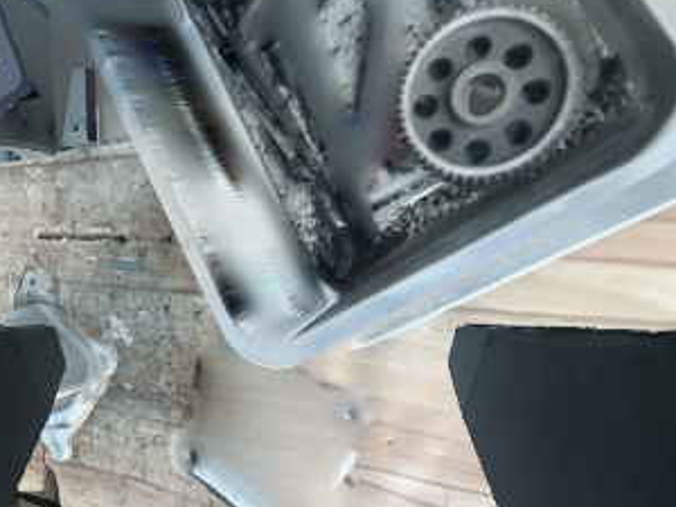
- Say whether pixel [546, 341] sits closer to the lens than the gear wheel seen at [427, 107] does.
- Yes.
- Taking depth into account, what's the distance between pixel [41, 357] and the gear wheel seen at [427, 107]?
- It's about 0.186 m.
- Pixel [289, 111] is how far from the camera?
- Around 0.292 m.
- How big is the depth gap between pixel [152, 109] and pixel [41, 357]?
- Pixel [152, 109] is farther by 0.178 m.
